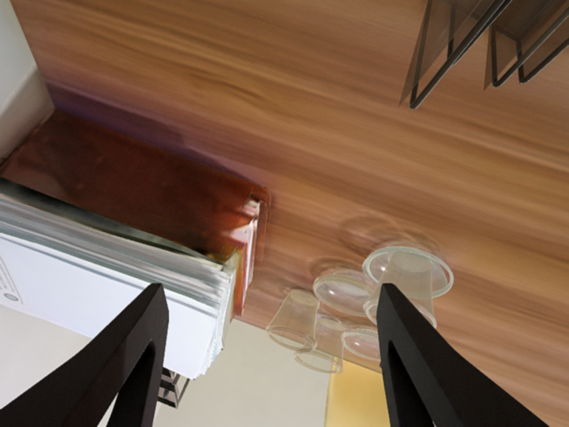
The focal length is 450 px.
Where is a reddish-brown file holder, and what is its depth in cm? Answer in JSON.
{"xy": [107, 172], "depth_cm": 59.5}
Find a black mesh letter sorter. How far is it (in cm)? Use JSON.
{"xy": [510, 19], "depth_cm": 31.4}
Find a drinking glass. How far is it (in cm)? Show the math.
Location: (326, 330)
Endpoints: (318, 371), (319, 312)
Span in pixels = sqrt((319 - 318)^2 + (371 - 312)^2) = 59 px
Physical span ≈ 11.4 cm
Depth = focal length * physical span / span in pixels = 450 * 11.4 / 59 = 86.9 cm
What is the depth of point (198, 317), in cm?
55.3
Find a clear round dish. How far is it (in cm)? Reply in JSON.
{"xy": [344, 288], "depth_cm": 75.9}
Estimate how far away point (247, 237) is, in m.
0.580
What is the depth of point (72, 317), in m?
0.657
